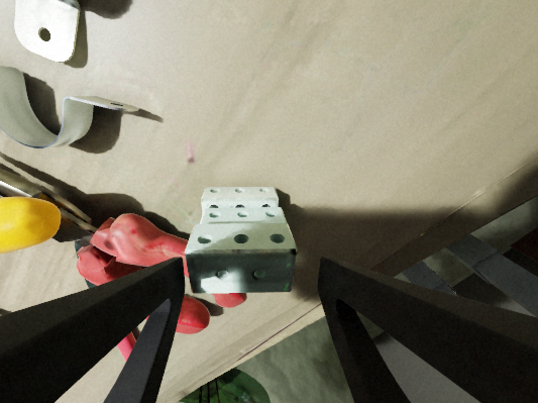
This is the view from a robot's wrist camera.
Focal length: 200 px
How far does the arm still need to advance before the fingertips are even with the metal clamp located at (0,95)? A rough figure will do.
The metal clamp located at (0,95) is 1 in ahead.
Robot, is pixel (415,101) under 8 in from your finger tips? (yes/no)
yes
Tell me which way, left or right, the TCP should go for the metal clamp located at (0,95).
The answer is left.
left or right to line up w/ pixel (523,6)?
I'm going with right.
